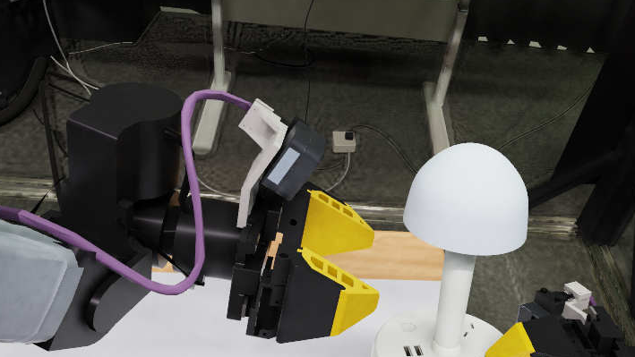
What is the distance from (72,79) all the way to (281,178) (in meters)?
1.721

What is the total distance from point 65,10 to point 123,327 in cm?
178.0

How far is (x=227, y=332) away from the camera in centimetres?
62.6

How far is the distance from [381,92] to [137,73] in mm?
835

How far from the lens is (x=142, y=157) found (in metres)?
0.380

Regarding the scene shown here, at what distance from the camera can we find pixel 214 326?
0.630 metres

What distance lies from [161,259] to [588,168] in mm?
1319

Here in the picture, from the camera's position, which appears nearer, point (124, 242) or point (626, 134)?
point (124, 242)

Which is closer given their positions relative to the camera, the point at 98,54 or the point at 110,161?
the point at 110,161

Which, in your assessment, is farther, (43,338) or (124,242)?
(124,242)

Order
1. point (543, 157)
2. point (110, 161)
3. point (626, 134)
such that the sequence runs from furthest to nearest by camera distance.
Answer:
point (543, 157)
point (626, 134)
point (110, 161)

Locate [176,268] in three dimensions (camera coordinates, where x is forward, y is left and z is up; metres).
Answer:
(0.416, 0.097, -0.062)

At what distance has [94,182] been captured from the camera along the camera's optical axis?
37.3 centimetres

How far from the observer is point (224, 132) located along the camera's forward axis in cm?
184.2

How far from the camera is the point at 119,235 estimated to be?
386mm

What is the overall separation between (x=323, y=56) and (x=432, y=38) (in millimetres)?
478

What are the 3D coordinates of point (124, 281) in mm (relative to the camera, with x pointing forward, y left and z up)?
(371, 118, -63)

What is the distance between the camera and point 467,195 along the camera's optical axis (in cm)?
38.5

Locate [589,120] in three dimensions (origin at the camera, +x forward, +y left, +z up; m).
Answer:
(1.469, -0.684, 0.146)

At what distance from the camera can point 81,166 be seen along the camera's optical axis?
37.2cm

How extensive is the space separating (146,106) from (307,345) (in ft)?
1.107

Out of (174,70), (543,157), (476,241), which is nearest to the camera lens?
(476,241)

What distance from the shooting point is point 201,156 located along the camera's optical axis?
172.2cm
